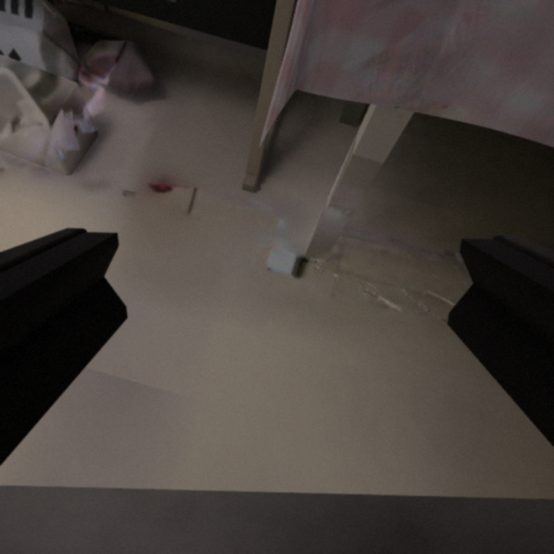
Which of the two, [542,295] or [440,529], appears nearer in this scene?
[440,529]

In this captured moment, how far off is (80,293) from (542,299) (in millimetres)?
86

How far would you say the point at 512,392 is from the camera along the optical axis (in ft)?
0.232

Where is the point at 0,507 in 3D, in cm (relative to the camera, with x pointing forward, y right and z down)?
(2.4, -1.6, 1.4)

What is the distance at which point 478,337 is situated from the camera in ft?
0.277

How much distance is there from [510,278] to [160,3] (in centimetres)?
85.1

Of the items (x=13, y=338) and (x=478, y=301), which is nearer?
(x=13, y=338)

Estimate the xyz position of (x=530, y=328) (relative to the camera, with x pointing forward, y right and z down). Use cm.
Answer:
(7.3, 4.6, 0.9)

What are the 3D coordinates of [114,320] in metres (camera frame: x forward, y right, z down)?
(0.092, -0.037, 0.010)

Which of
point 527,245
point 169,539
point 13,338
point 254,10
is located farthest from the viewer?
point 254,10

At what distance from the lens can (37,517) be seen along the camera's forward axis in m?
0.023

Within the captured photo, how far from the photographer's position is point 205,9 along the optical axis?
716 millimetres

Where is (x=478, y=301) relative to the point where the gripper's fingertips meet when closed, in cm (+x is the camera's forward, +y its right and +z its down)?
(-2.0, 4.2, 1.0)

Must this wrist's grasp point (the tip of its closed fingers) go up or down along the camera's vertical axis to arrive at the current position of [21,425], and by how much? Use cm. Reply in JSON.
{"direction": "down", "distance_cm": 2.6}

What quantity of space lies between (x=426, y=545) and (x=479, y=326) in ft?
0.237

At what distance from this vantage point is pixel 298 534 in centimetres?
2.3

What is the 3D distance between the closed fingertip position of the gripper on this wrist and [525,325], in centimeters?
5.7

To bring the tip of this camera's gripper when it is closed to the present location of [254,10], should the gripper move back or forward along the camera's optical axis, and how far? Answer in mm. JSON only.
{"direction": "forward", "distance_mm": 592}

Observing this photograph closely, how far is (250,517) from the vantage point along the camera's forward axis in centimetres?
2.3

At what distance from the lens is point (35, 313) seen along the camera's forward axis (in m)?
0.065

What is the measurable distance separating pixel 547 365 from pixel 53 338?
85mm

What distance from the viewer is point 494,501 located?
0.024m

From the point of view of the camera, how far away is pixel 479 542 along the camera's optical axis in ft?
0.074

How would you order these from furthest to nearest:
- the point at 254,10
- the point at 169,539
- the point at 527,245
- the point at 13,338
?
the point at 254,10 > the point at 527,245 > the point at 13,338 > the point at 169,539

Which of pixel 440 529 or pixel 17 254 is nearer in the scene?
pixel 440 529
